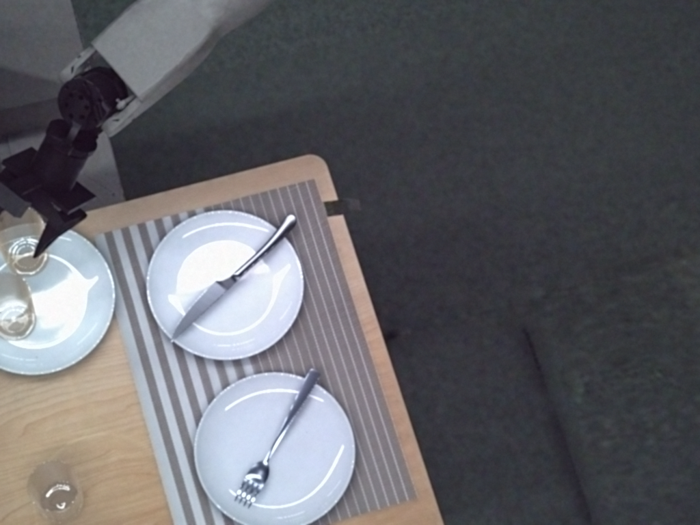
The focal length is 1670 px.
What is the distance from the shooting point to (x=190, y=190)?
2.211 metres

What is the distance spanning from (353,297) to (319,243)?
86 millimetres

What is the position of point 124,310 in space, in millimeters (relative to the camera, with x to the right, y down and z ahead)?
(-290, 62, 2150)

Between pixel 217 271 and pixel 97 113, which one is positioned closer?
pixel 97 113

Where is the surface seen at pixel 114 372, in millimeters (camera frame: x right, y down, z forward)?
(-299, 140, 2126)

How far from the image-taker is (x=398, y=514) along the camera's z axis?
2.102 metres

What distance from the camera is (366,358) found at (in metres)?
2.159

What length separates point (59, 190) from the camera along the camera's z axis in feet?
6.494

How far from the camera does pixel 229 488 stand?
208.5cm

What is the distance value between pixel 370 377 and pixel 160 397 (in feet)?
0.886

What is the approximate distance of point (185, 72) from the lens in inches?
76.78

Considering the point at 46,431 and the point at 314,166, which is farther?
the point at 314,166

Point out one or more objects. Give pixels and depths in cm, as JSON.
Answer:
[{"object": "metal utensil", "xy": [262, 469], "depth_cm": 209.0}, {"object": "table knife", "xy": [201, 301], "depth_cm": 214.1}, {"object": "clear glass", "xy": [62, 502], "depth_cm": 206.2}]

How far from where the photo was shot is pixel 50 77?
2.540 metres

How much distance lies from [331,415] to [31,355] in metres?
0.387

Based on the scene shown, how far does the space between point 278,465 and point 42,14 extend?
884mm

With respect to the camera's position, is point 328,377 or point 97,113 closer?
point 97,113

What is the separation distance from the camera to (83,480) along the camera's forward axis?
2080 mm
